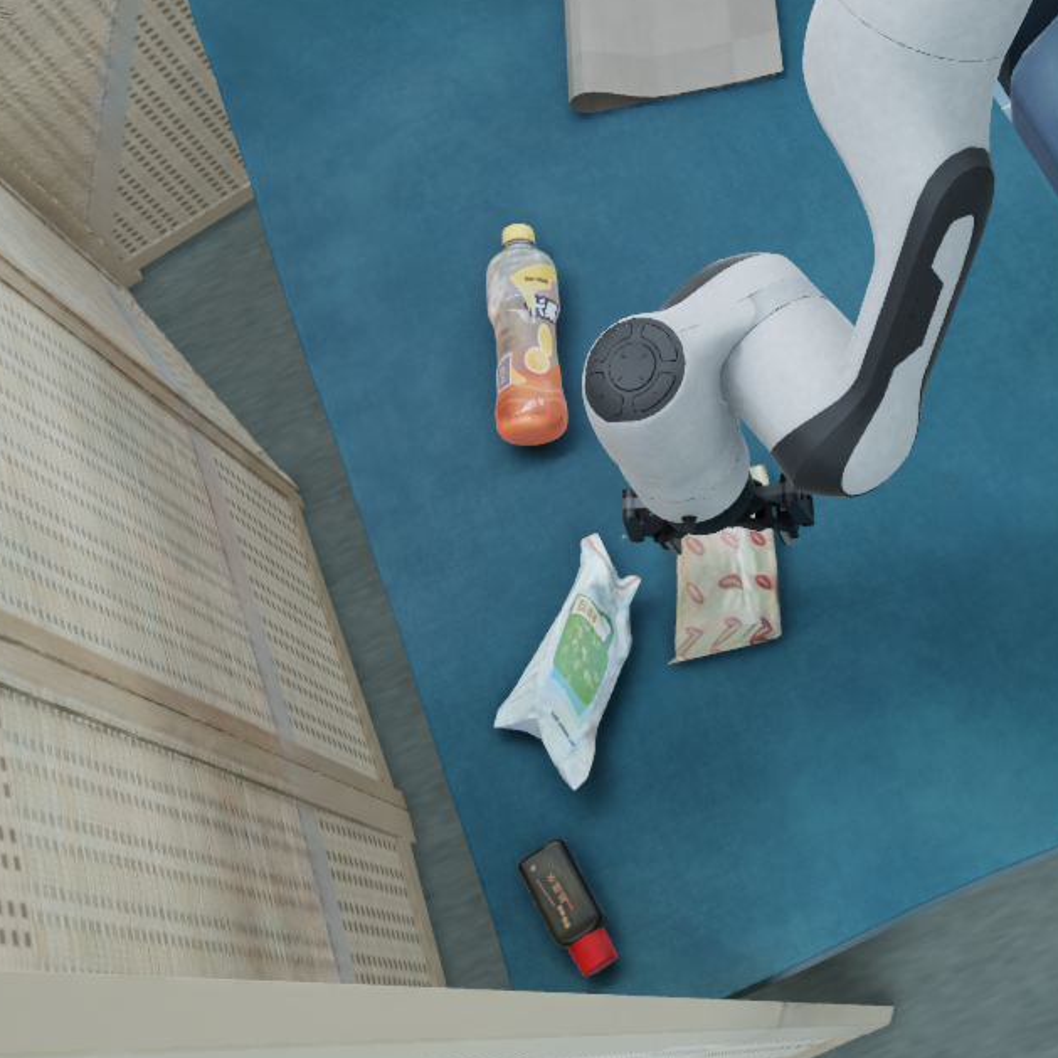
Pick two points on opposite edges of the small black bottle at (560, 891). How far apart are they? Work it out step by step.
True size ≈ 8.0 cm
Edges: (538, 849), (585, 936)
Apparent size = √((585 - 538)² + (936 - 849)²) = 99 px
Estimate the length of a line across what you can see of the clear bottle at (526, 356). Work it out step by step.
True size ≈ 20.6 cm
Edges: (518, 238), (533, 445)
Apparent size = √((533 - 518)² + (445 - 238)²) = 208 px
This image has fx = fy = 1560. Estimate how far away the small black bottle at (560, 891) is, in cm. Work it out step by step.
Distance = focal length · true size / apparent size = 1560 · 8.0 / 99 = 126.1 cm
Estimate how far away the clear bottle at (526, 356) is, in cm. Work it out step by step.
Distance = focal length · true size / apparent size = 1560 · 20.6 / 208 = 154.5 cm
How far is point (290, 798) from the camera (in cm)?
177.4
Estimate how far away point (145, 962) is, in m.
1.342
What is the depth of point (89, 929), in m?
1.279
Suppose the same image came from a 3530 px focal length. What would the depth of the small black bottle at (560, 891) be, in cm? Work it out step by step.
Distance = focal length · true size / apparent size = 3530 · 8.0 / 99 = 285.3 cm
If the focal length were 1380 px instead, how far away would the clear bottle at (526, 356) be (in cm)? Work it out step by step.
Distance = focal length · true size / apparent size = 1380 · 20.6 / 208 = 136.7 cm
